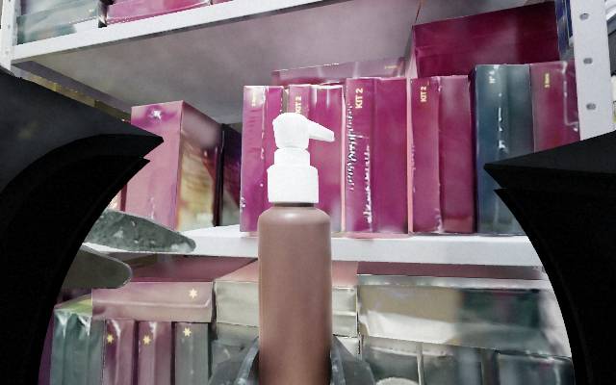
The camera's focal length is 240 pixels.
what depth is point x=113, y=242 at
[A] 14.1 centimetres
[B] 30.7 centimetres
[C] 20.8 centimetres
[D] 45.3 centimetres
[A]
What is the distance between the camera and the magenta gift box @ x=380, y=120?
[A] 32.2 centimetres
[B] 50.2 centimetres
[A]
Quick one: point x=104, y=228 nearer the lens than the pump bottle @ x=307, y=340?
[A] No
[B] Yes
[A]
